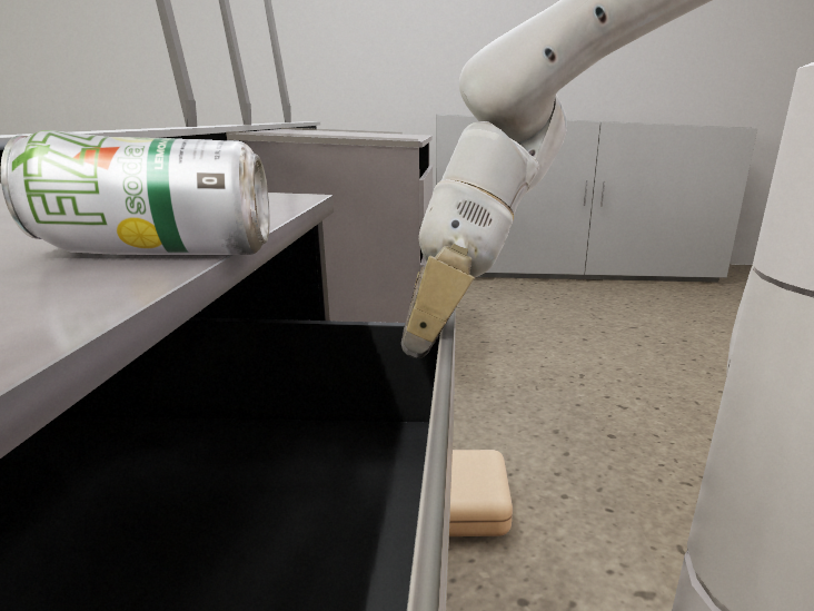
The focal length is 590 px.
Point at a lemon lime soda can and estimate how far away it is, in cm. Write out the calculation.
Position in the image: (156, 203)
Edge pixels: (131, 254), (138, 138)
Size in pixels = √((138 − 131)² + (254 − 138)²) = 116 px
Actual size ≈ 6.2 cm
Depth = focal length × actual size ÷ size in pixels = 590 × 6.2 ÷ 116 = 31.5 cm
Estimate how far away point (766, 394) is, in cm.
32.8
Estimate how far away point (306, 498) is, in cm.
53.3
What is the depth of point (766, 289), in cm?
32.4
